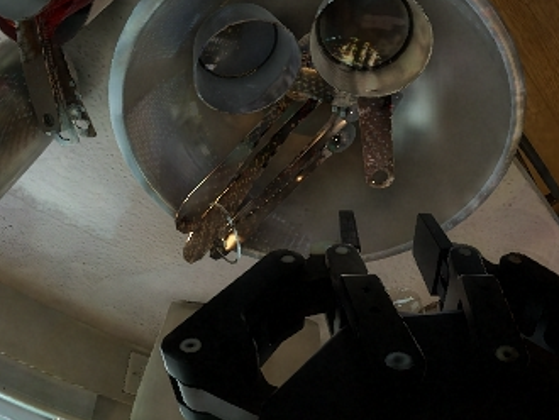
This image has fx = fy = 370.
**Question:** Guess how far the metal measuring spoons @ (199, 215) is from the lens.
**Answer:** 212mm

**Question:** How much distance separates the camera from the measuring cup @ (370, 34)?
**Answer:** 172mm

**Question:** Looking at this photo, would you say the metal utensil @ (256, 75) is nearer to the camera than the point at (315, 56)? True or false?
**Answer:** False

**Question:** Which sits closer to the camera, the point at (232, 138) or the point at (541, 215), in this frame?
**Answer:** The point at (232, 138)

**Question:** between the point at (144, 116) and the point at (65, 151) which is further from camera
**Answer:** The point at (65, 151)

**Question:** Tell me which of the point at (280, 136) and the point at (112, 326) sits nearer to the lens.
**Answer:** The point at (280, 136)

